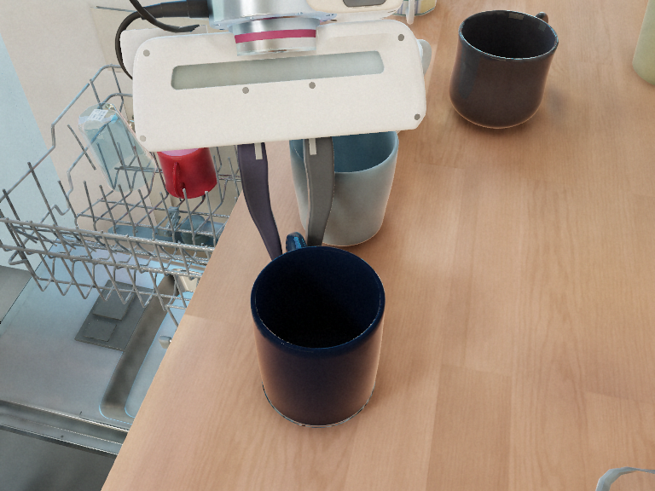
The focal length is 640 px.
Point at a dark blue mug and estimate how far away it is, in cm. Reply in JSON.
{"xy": [321, 334], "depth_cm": 48.5}
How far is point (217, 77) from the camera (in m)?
0.428
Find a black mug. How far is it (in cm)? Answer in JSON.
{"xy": [489, 66], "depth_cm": 61.1}
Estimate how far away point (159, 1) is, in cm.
100.6
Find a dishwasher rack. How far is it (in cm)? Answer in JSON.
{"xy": [204, 234], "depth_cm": 97.2}
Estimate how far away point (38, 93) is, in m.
1.204
